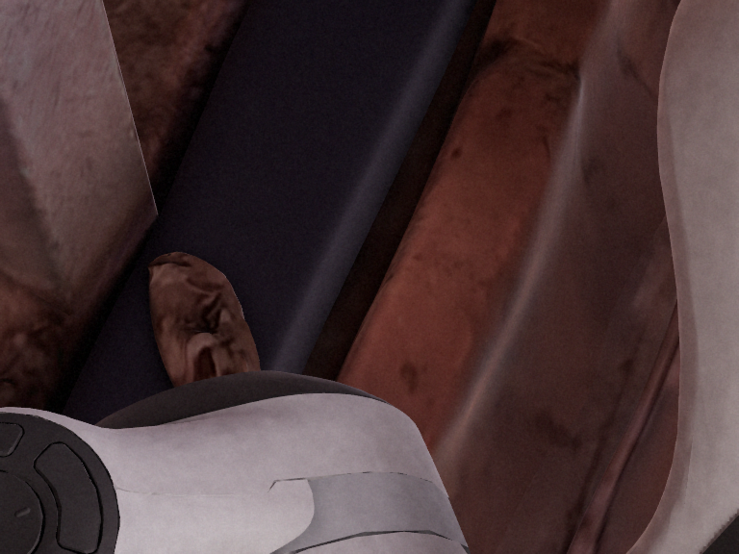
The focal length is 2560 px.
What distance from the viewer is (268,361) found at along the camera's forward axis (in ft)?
3.936

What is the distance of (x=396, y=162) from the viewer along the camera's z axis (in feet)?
4.186

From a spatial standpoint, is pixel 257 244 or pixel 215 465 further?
pixel 257 244

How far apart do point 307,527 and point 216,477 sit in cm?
2.8

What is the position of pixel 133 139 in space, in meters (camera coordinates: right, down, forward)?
(-0.110, -0.064, 1.190)

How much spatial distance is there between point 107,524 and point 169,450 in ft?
0.127

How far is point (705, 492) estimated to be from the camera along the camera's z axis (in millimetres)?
593

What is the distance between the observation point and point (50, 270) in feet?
3.871

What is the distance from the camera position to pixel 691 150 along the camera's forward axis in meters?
0.593

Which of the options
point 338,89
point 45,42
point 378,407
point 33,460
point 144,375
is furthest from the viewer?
point 338,89

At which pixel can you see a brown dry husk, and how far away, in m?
(210, 342), 1.176 m

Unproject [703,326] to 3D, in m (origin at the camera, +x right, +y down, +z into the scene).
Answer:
(0.077, 0.011, 0.592)

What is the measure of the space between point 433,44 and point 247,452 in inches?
25.61

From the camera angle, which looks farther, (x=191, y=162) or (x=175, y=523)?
(x=191, y=162)

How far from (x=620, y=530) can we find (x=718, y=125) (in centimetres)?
71.9

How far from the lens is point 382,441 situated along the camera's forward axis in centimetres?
71.1

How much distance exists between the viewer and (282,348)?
1.205 m

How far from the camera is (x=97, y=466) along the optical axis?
0.654 meters
